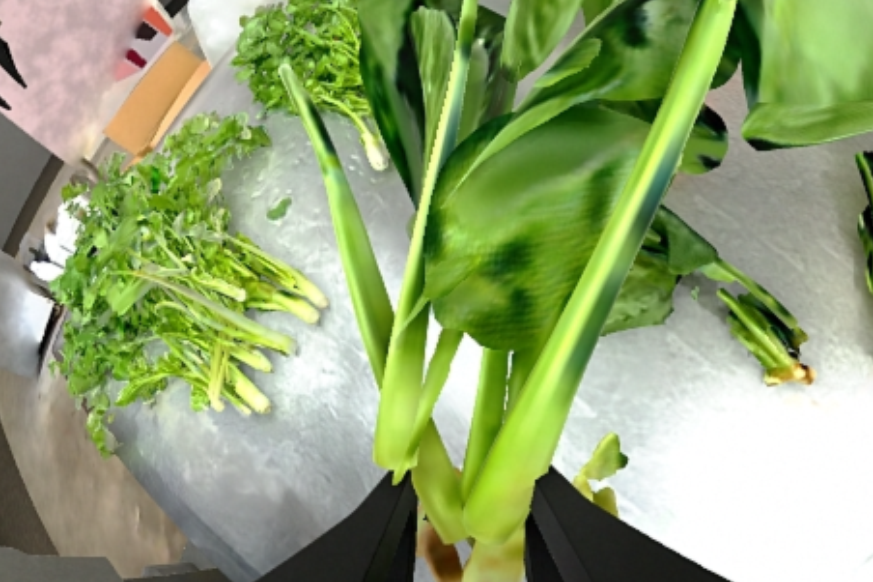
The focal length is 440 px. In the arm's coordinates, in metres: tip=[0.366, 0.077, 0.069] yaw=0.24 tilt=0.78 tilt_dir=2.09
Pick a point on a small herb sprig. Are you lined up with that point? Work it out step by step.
Small herb sprig: at (134, 291)
Where the gripper would land, going straight down: (523, 460)
Error right in the image ≈ -0.244 m
Error up in the image ≈ 0.093 m
Image right, in the arm's axes = (cos(yaw), sin(yaw)) = (cos(0.24), sin(0.24)) = (0.971, 0.238)
Image up, in the arm's axes = (-sin(yaw), cos(yaw)) = (-0.238, 0.971)
Move = error right × image right + error up × image up = -0.244 × (0.971, 0.238) + 0.093 × (-0.238, 0.971) = (-0.259, 0.032) m
New position = tip + move = (0.366, 0.077) + (-0.259, 0.032) = (0.107, 0.109) m
Distance to move = √((-0.259)² + 0.032²) = 0.261 m
Lined up (within 0.02 m)? 0.261 ≥ 0.02, so no
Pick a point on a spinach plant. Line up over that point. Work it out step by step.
Spinach plant: at (676, 248)
Where the gripper would land, going straight down: (523, 460)
Error right in the image ≈ 0.082 m
Error up in the image ≈ 0.085 m
Image right, in the arm's axes = (cos(yaw), sin(yaw)) = (cos(0.24), sin(0.24)) = (0.971, 0.238)
Image up, in the arm's axes = (-sin(yaw), cos(yaw)) = (-0.238, 0.971)
Move = error right × image right + error up × image up = 0.082 × (0.971, 0.238) + 0.085 × (-0.238, 0.971) = (0.059, 0.102) m
New position = tip + move = (0.366, 0.077) + (0.059, 0.102) = (0.425, 0.179) m
Distance to move = √(0.059² + 0.102²) = 0.118 m
Already lined up (within 0.02 m)? 0.118 ≥ 0.02, so no
